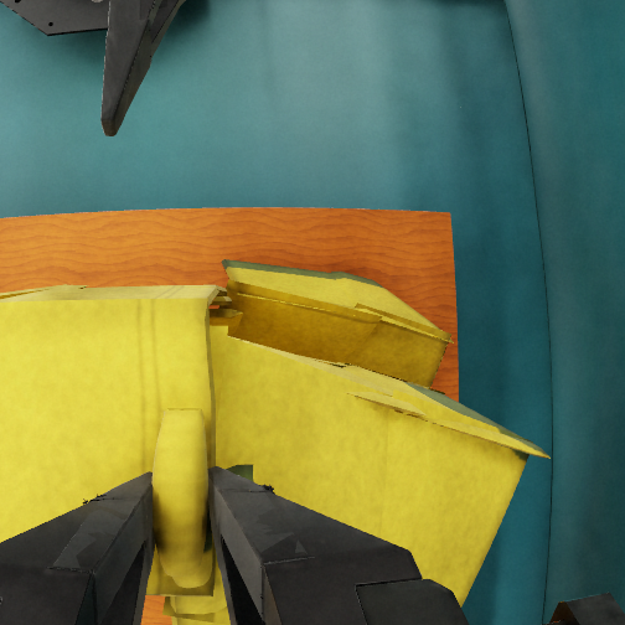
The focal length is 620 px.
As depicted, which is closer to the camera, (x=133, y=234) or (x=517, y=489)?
(x=133, y=234)

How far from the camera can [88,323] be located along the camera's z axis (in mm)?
159

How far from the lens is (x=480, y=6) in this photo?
21.56 inches

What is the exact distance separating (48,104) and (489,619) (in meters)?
0.584

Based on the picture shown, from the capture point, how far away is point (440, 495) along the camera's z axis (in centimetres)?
22.6

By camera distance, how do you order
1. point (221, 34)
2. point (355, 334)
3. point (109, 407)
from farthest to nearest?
1. point (221, 34)
2. point (355, 334)
3. point (109, 407)

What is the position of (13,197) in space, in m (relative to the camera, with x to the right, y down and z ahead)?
(-0.232, -0.096, 0.447)

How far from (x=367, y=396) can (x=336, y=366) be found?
0.257 feet

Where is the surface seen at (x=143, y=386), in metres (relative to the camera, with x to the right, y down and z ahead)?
(-0.044, 0.019, 0.158)

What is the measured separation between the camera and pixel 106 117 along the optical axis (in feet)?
0.538

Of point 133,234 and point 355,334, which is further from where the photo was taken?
point 133,234

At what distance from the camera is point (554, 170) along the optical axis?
52.2cm

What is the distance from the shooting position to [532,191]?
539mm

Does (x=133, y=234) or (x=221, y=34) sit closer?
(x=133, y=234)

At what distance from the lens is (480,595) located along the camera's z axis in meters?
0.501

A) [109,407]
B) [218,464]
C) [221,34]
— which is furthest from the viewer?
[221,34]

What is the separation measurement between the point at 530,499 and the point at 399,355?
0.269m

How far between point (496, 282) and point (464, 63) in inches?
7.90

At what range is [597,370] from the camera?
0.495 meters

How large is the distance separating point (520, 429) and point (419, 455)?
330 millimetres

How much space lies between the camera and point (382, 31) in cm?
52.3

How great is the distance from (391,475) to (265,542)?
12.8cm

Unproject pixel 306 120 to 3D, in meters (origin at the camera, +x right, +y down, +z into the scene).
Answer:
(-0.001, -0.158, 0.500)
